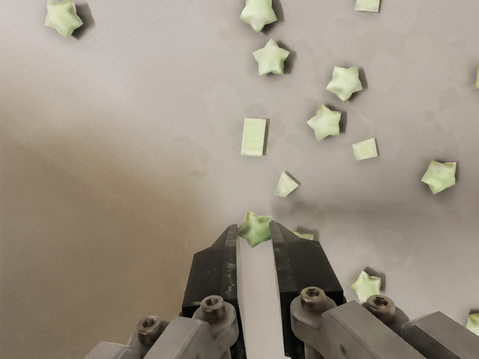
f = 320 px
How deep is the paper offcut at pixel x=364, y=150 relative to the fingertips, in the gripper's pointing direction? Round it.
0.02 metres

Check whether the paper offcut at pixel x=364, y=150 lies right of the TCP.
Yes

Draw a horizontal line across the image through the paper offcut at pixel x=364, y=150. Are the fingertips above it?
No

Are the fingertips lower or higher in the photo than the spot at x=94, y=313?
Higher

